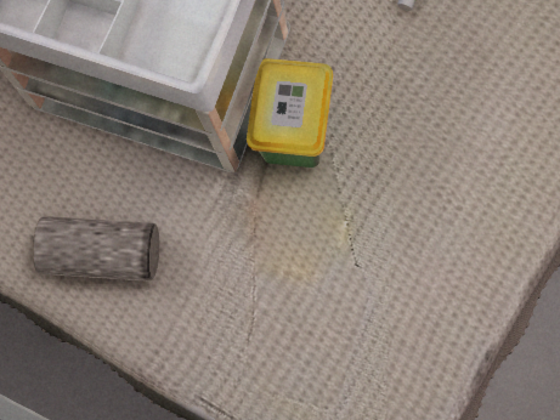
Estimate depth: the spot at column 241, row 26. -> 4.6 feet
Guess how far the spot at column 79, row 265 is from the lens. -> 5.0 feet
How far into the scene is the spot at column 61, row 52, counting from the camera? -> 4.5 feet
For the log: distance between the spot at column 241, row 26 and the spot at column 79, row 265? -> 0.9 feet
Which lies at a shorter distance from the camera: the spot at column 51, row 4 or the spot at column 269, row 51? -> the spot at column 51, row 4
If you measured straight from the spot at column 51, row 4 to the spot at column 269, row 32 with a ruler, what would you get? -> 0.8 feet
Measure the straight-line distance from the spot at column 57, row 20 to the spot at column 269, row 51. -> 0.8 feet
